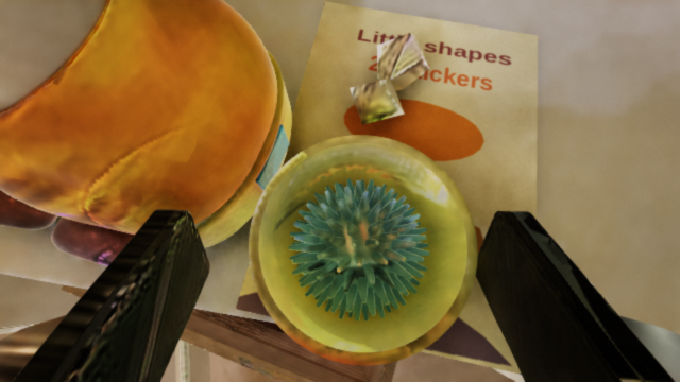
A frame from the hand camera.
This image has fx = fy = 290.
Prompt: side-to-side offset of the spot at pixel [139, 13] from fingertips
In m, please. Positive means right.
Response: -0.049

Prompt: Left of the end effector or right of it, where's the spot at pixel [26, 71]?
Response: left

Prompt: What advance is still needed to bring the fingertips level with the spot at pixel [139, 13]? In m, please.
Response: 0.023

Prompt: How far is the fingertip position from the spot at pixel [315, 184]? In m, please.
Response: 0.024

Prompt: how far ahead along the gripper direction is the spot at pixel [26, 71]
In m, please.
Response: 0.005

